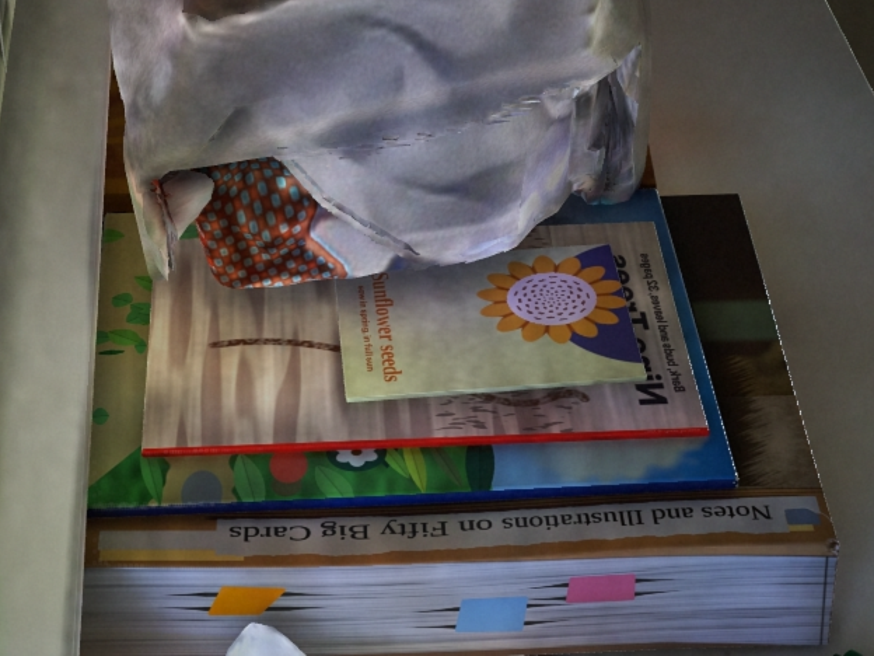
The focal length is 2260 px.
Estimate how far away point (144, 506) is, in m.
0.87
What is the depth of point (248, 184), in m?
0.94
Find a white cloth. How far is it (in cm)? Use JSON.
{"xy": [476, 2], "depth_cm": 91.9}
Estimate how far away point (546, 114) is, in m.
0.96
